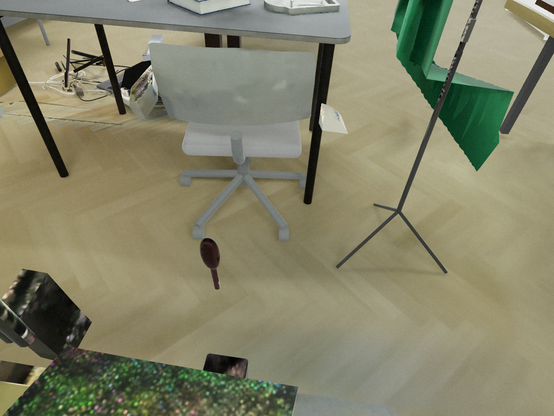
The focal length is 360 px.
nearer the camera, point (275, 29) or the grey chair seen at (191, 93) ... The grey chair seen at (191, 93).
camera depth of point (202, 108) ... 105.1 cm.
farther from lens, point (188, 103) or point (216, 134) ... Point (216, 134).
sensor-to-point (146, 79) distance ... 100.6 cm.
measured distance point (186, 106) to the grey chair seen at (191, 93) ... 6.7 cm.
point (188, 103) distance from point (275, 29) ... 39.9 cm.
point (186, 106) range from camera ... 106.1 cm.
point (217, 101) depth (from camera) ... 101.3 cm.
